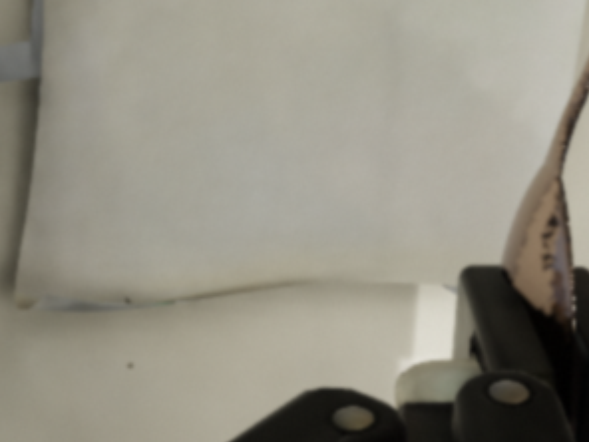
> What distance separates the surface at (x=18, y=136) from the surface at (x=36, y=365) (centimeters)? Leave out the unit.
5.2
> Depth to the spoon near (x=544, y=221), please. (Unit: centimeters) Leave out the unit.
15.4
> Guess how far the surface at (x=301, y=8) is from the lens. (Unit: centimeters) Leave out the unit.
25.1
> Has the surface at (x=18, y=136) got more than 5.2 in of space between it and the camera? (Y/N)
Y.
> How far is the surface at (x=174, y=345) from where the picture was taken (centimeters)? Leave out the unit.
26.3
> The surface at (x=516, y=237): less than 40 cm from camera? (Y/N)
Y.
